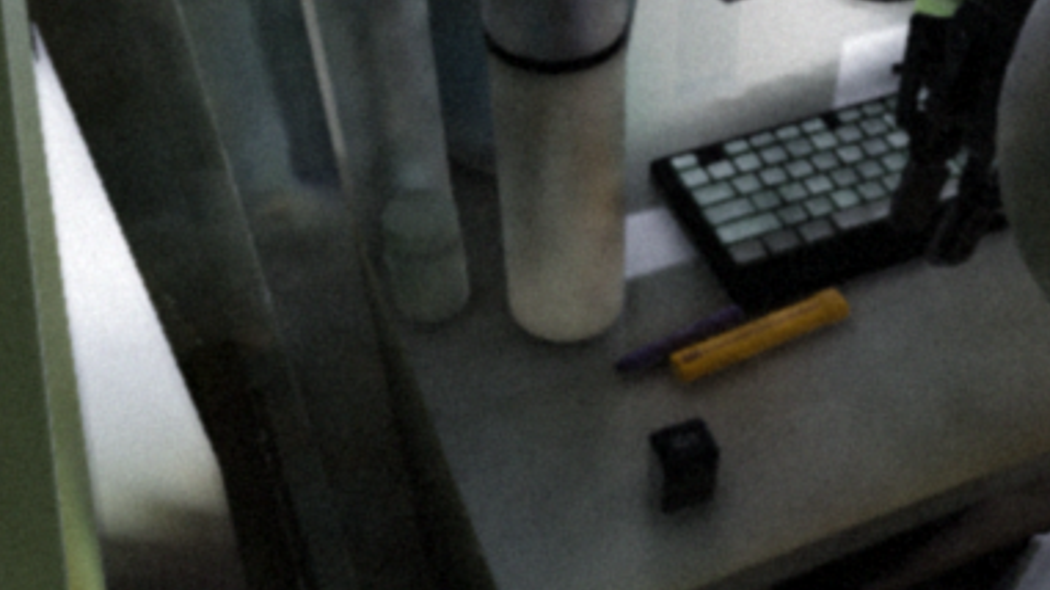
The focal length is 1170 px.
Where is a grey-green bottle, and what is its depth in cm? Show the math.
Location: (428, 260)
Opposite edges: (417, 190), (434, 322)
Size in the image = √((434 − 417)² + (322 − 190)²) = 133 px
Physical size ≈ 7.3 cm
Depth = focal length × physical size ÷ size in the image = 1170 × 7.3 ÷ 133 = 64.2 cm
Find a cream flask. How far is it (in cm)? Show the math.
Location: (560, 194)
Opposite edges: (493, 122), (624, 122)
Size in the image = 624 − 493 = 131 px
Physical size ≈ 6.1 cm
Depth = focal length × physical size ÷ size in the image = 1170 × 6.1 ÷ 131 = 54.5 cm
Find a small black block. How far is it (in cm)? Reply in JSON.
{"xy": [679, 483], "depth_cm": 54.5}
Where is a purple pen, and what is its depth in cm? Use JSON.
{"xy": [726, 315], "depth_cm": 64.2}
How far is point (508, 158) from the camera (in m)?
0.558
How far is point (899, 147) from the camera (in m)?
0.736
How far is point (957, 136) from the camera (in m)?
0.593
